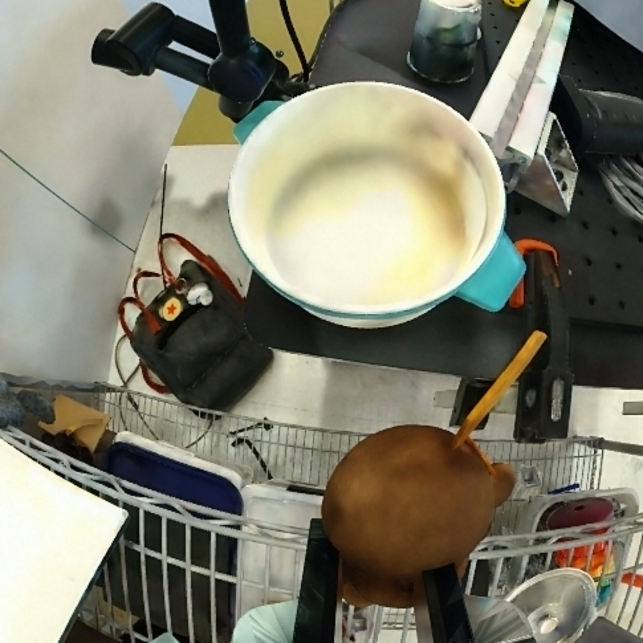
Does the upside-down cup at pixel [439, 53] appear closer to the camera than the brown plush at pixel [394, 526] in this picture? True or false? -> false
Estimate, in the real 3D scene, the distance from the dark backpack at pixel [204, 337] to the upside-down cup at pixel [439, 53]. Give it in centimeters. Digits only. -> 76.6
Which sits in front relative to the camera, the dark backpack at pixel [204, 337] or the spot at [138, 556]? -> spot at [138, 556]
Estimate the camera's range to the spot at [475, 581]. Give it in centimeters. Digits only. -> 58.3
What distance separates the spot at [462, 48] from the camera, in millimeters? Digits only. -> 190
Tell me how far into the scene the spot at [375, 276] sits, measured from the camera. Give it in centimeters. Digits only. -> 19.8
